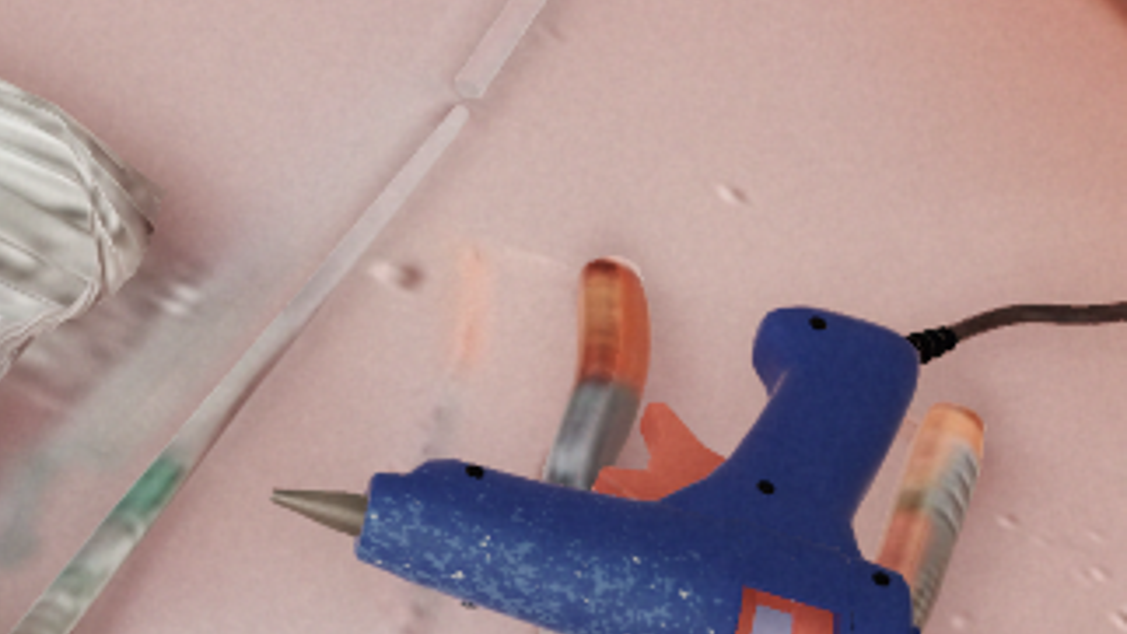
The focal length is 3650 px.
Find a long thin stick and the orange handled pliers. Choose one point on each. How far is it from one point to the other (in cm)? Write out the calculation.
Long thin stick: pixel (124, 520), depth ≈ 71.7 cm
Orange handled pliers: pixel (596, 425), depth ≈ 74.6 cm
Offset across the image ≈ 9.7 cm
Depth offset = 74.6 - 71.7 = 2.9 cm
Straight-line distance = √(offset across the image² + depth offset²) = √(9.7² + 2.9²) = 10.1 cm
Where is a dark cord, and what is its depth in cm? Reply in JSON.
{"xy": [1079, 309], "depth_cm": 79.1}
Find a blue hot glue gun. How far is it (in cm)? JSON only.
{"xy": [712, 555], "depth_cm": 69.8}
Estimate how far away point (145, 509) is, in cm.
72.0
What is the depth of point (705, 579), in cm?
69.3
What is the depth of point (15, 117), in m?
0.743
